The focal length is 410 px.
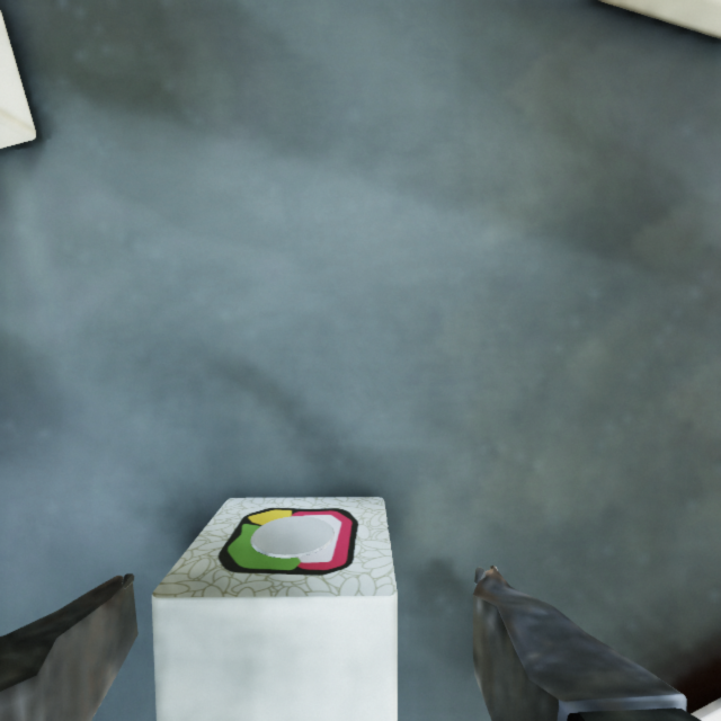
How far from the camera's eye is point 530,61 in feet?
0.303

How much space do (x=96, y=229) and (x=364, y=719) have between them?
0.359 feet

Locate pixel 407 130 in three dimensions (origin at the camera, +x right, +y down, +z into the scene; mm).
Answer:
(11, -52, 93)

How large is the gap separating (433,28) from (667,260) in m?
0.075

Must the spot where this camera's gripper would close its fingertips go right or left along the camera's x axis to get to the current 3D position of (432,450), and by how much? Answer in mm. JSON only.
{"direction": "right", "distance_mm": 28}

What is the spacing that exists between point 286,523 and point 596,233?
3.70 inches

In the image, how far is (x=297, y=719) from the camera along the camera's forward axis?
0.062 meters

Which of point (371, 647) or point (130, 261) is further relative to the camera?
point (130, 261)

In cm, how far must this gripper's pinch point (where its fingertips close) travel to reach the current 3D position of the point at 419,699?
5.4

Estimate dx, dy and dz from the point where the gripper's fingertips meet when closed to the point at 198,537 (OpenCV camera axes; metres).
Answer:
(-0.020, -0.009, 0.000)

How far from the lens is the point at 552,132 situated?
0.093 metres

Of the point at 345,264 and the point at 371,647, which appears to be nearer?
the point at 371,647

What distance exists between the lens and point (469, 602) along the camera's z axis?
3.95 inches

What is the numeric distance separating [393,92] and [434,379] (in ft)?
0.215

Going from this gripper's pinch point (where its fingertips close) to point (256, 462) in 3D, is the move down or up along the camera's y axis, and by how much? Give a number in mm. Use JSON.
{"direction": "up", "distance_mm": 18}

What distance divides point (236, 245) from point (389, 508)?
72 mm

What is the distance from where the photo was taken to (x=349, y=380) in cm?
9.7

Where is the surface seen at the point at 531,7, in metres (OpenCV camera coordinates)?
(0.038, -0.079, 0.092)

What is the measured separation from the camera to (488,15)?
0.092 metres

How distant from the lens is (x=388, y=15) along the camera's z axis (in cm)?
9.2

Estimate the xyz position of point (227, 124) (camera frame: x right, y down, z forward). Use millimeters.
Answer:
(-30, -54, 93)

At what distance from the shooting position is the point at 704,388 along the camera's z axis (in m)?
0.097

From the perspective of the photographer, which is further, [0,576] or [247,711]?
[0,576]

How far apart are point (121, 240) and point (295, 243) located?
0.132 feet

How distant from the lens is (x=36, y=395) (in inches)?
3.83
